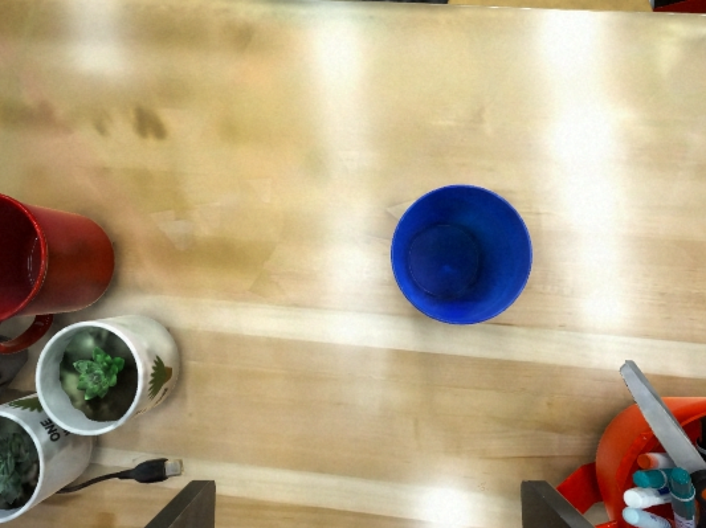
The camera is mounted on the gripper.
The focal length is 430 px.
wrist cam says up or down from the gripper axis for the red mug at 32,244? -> Should be up.
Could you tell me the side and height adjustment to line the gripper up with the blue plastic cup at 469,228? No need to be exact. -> The move is 8 cm right and 12 cm up.
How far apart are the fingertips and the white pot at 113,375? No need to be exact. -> Something like 26 cm.
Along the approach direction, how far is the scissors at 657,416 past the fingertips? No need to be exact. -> Close to 10 cm.
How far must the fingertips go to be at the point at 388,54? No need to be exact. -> About 33 cm.
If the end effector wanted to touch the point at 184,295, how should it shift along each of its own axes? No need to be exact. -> 15 cm left, 7 cm up and 22 cm forward in the gripper frame.
